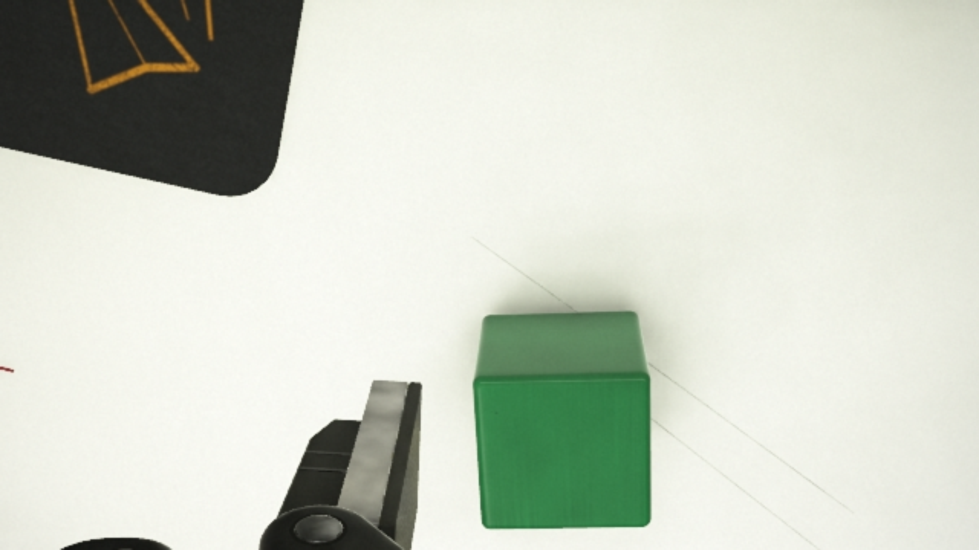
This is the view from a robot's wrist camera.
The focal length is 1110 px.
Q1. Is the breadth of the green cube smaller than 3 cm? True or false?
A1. false

